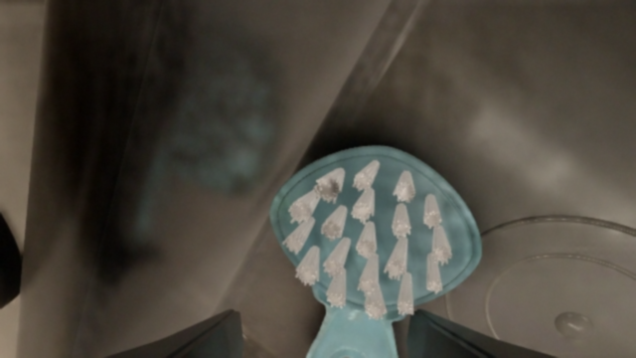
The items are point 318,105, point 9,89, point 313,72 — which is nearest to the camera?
point 9,89

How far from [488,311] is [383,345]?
0.110ft

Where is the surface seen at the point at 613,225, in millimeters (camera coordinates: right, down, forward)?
(56, 9, 105)

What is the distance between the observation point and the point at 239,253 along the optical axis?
0.145 meters

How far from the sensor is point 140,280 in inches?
3.23

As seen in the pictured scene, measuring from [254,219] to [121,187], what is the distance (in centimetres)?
7.5

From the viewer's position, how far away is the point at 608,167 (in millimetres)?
101

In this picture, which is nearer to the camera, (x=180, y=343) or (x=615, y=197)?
(x=180, y=343)

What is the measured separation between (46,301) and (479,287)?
0.093 m

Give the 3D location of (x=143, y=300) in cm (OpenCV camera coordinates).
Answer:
(-2.9, 2.0, 9.2)

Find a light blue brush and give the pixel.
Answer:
[390,242]

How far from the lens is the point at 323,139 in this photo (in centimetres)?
12.6

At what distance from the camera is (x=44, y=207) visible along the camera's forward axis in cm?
6.1

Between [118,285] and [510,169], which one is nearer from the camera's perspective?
[118,285]

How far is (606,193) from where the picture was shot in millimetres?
103

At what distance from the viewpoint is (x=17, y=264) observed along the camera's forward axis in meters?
0.084

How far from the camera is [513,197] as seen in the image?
11.3 centimetres
